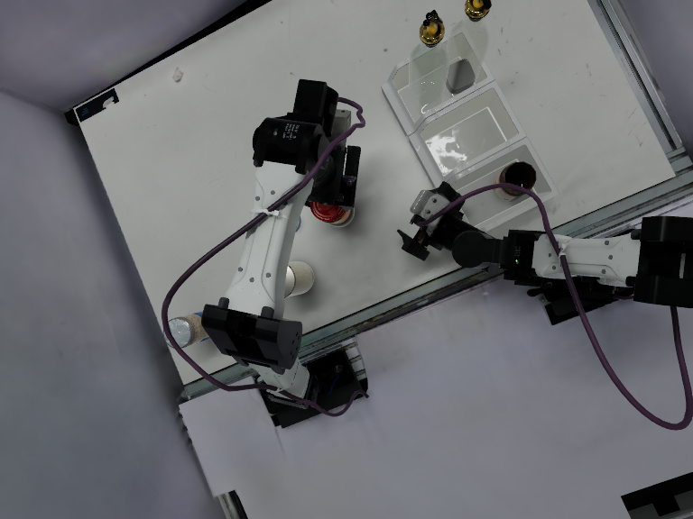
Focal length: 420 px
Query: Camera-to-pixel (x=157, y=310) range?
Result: around 965 millimetres
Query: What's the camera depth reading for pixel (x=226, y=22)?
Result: around 1014 millimetres
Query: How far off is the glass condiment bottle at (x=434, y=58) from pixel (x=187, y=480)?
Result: around 948 millimetres
